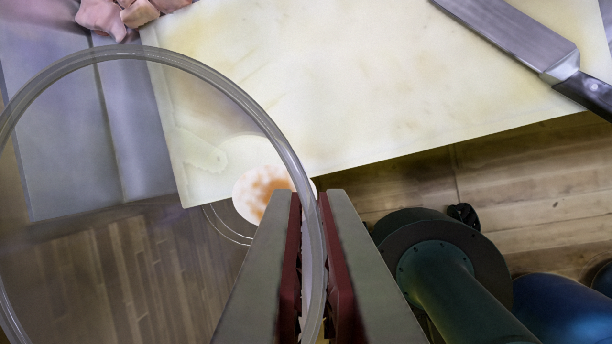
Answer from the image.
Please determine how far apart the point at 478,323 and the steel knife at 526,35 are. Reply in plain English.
About 52.0 centimetres apart.
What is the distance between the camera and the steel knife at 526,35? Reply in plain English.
That's 25.6 centimetres.
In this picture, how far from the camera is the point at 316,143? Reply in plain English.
It's 29.9 centimetres away.
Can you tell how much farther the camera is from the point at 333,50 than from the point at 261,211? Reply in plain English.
16.5 centimetres behind.
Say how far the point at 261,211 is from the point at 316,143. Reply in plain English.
Somewhere around 18.6 centimetres.
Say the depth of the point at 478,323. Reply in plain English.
The point at 478,323 sits about 48.6 centimetres away.
